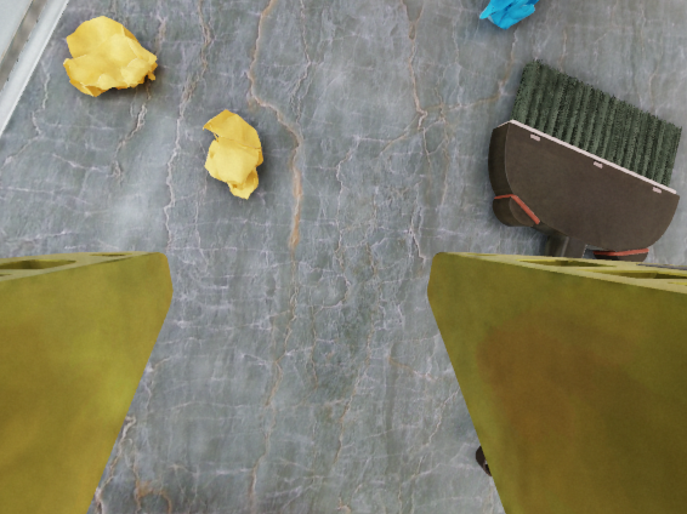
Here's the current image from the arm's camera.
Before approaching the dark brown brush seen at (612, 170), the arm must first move 0.23 m right and 0.00 m up.
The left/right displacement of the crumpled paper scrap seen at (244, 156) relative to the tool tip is 0.04 m left.
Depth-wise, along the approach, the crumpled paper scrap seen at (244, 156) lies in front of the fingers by 0.11 m.
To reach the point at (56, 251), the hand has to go left.
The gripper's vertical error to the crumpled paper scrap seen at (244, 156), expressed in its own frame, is 0.02 m up.
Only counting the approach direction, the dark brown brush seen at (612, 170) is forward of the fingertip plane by 0.14 m.
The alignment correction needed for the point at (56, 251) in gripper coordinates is 0.16 m left and 0.04 m down.
